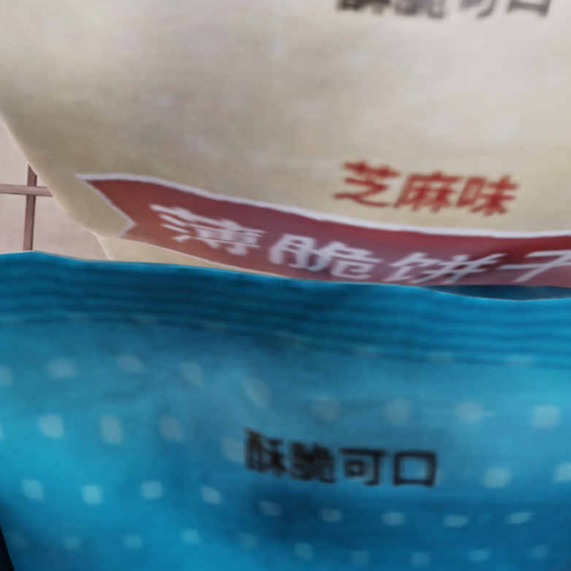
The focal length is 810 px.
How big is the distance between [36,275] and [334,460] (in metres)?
0.034

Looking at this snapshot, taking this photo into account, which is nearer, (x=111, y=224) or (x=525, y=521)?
(x=525, y=521)

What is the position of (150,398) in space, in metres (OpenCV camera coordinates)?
(-0.014, 0.011, 0.082)

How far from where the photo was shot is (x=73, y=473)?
8.5 centimetres

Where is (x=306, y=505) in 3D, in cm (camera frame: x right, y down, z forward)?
(0.2, 2.3, 8.6)

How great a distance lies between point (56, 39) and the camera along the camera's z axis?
74 mm

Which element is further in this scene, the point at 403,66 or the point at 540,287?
the point at 540,287

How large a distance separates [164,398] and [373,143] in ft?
0.107

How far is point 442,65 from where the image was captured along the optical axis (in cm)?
7.5

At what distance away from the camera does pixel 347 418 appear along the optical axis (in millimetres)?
79

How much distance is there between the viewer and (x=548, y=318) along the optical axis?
0.227 ft

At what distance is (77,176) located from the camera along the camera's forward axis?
0.305ft

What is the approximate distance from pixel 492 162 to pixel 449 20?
15 millimetres

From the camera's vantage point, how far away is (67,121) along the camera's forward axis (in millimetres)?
81

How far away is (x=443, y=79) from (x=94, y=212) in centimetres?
4.9

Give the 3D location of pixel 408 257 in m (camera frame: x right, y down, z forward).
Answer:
(0.014, -0.003, 0.094)

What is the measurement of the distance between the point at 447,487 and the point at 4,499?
47 mm

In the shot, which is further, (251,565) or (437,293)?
(251,565)

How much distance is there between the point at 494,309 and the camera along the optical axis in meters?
0.068

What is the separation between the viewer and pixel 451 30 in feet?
0.242

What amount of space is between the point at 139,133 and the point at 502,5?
0.037 meters
